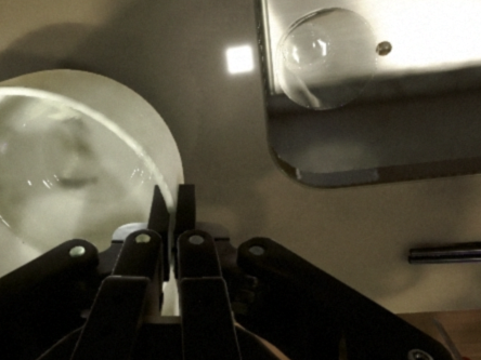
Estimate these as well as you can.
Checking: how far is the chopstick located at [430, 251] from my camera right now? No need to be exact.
Close to 9 inches.

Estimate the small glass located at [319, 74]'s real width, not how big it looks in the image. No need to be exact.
My estimate is 3 inches.

